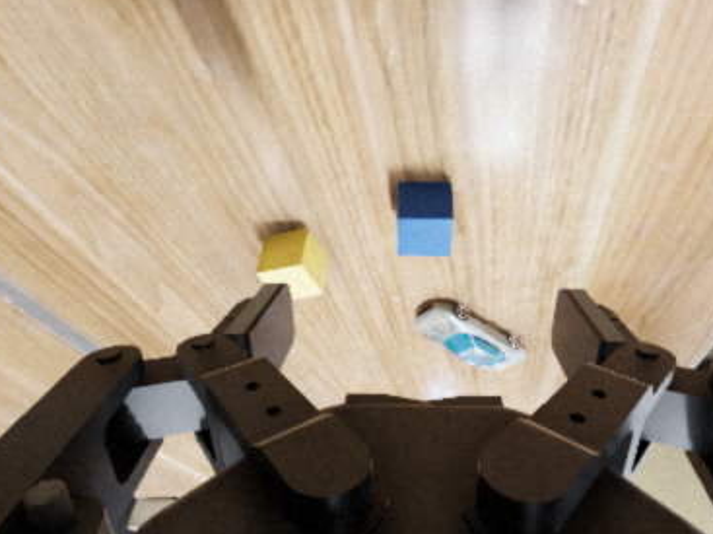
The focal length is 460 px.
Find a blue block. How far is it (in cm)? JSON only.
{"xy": [418, 230], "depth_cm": 20.9}
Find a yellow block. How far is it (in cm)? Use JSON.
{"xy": [302, 263], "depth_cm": 23.0}
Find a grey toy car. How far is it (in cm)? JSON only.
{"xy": [471, 331], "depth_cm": 30.1}
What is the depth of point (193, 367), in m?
0.097
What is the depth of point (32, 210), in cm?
23.7
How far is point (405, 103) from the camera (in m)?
0.186
